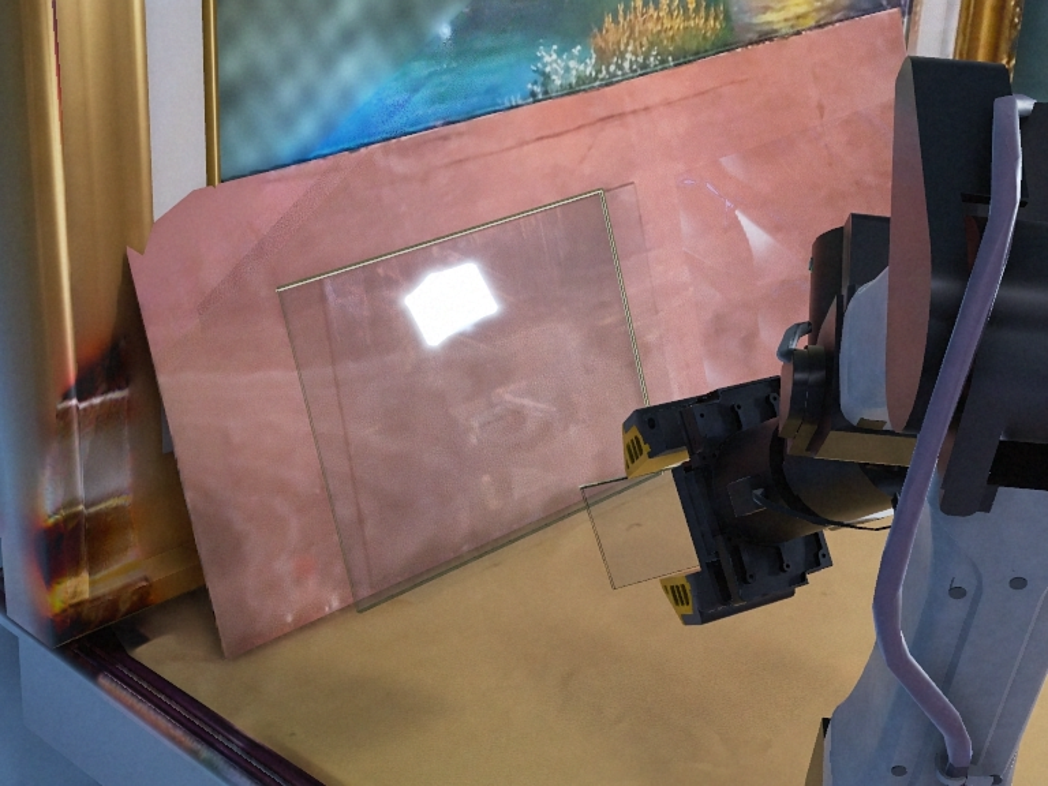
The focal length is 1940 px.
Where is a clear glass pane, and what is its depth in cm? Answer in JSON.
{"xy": [538, 343], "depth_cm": 116.1}
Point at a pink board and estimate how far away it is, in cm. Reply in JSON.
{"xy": [213, 410], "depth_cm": 101.0}
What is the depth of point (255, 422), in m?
1.028
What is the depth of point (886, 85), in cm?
139.7
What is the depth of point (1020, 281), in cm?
51.5
